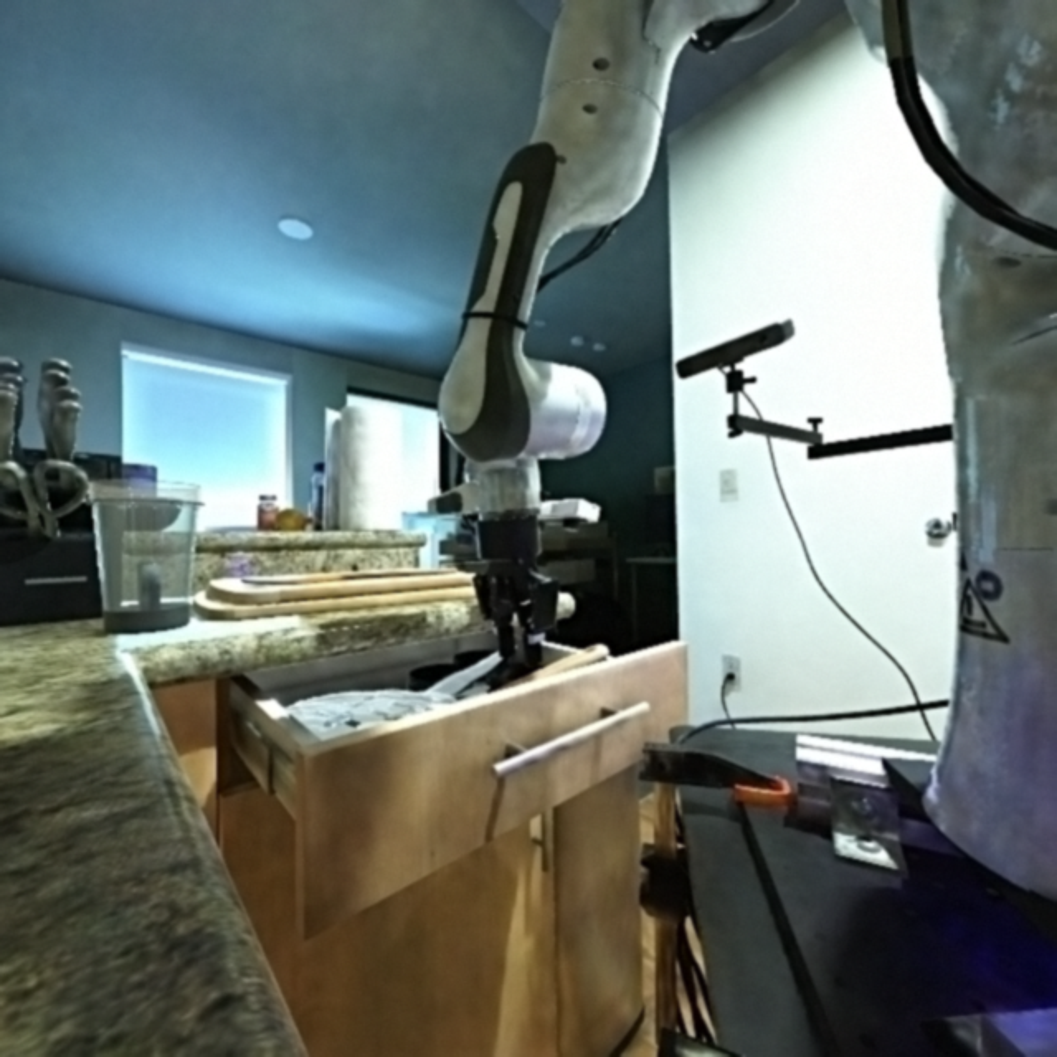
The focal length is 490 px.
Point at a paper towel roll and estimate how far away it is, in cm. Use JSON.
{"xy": [369, 481], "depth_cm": 106.8}
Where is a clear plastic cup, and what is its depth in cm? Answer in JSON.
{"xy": [159, 516], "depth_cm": 50.9}
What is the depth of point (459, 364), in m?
0.421
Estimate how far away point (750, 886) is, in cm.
29.3
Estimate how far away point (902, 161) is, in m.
1.420
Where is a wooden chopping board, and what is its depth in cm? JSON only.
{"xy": [203, 605], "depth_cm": 60.9}
